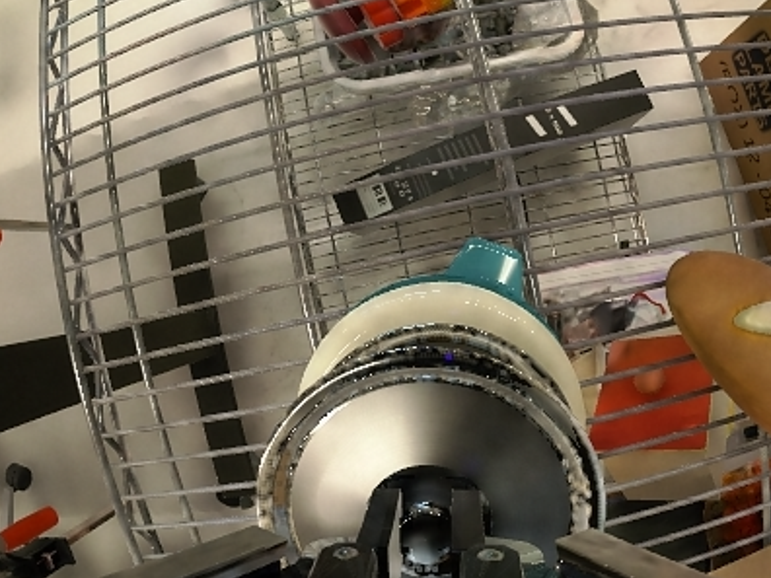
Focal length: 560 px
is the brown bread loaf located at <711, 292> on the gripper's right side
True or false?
true

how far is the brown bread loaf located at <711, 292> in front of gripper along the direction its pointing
3.4 inches

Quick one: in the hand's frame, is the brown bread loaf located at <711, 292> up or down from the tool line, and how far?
2.4 inches up

